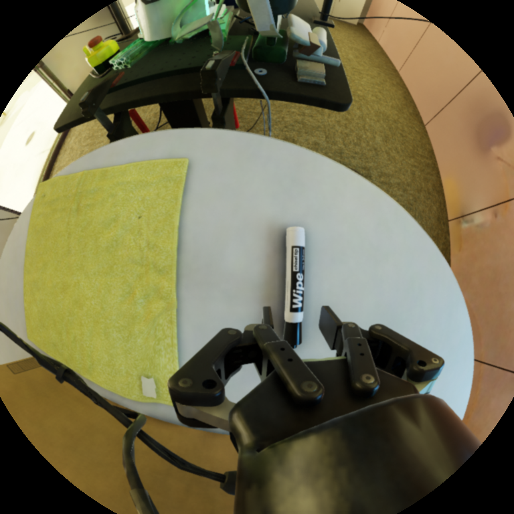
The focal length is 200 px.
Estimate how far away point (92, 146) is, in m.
1.001
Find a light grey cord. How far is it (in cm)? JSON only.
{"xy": [242, 49], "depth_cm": 19.4}
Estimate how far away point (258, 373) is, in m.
0.106
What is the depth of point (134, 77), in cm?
20.3
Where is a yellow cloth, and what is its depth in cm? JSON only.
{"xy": [126, 346], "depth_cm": 19.0}
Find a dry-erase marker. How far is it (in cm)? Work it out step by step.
Position in the image: (290, 306)
Edge pixels: (293, 322), (296, 227)
Apparent span = sqrt((296 - 293)^2 + (322 - 227)^2) = 95 px
Actual span: about 9.2 cm
Depth = focal length * actual span / apparent span = 200 * 9.2 / 95 = 19.4 cm
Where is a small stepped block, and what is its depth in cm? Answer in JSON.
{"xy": [316, 71], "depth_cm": 20.0}
